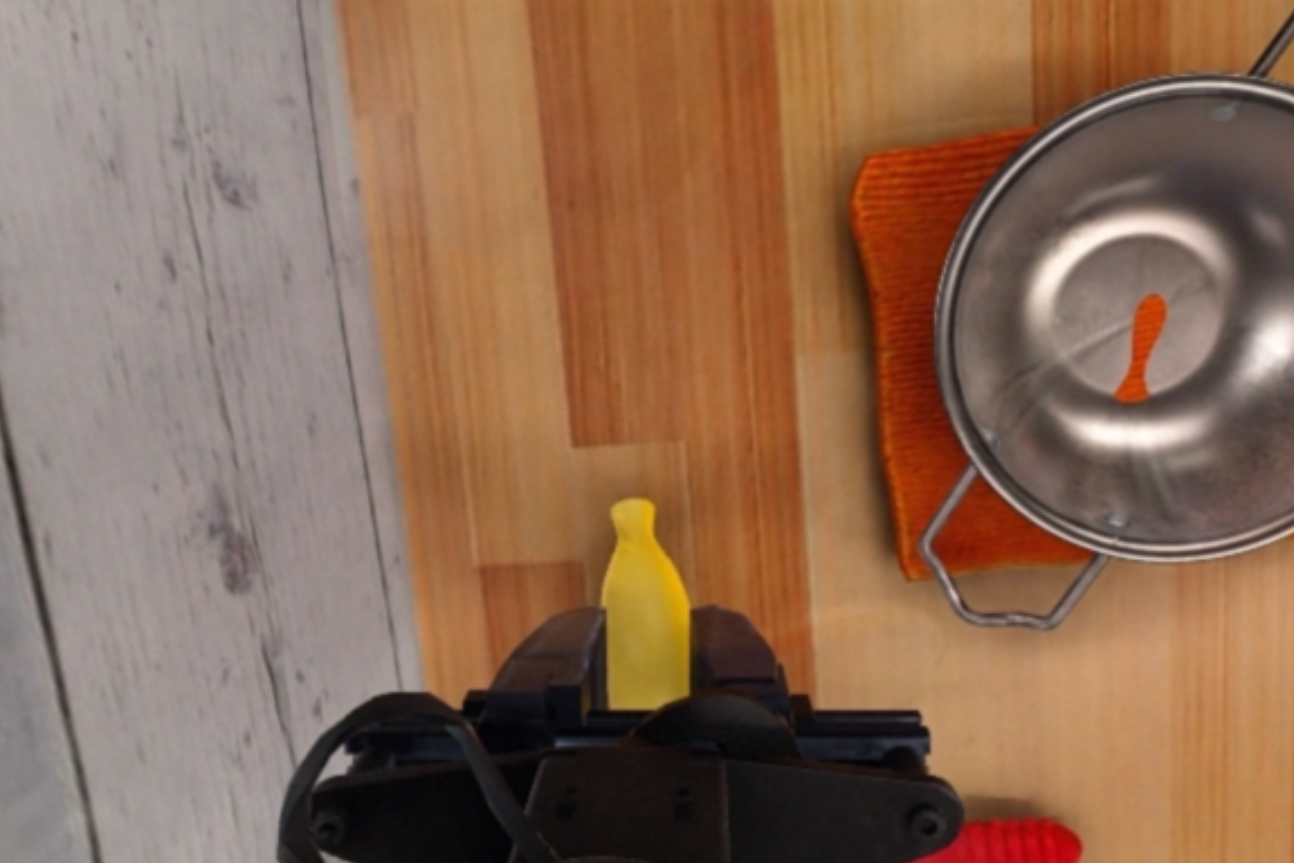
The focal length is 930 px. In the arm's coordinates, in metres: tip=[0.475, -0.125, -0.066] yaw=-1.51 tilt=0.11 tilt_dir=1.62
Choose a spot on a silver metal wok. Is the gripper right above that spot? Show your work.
Silver metal wok: at (1180, 475)
Going straight down, the gripper lands at: (664, 617)
Gap right in the picture: about 0.118 m
Gap up in the picture: about 0.037 m
Picture right, in the arm's axes = (cos(yaw), sin(yaw)) = (cos(-1.51), sin(-1.51)) = (0.061, -0.998)
Picture up, in the arm's axes = (-sin(yaw), cos(yaw)) = (0.998, 0.061)
Move = gap right * picture right + gap up * picture up = 0.118 * (0.061, -0.998) + 0.037 * (0.998, 0.061) = (0.044, -0.116) m
New position = tip + move = (0.475, -0.125) + (0.044, -0.116) = (0.519, -0.241) m
Length of the move = sqrt(0.044^2 + (-0.116)^2) = 0.124 m
Lined up (within 0.02 m)? 0.124 >= 0.02, so no
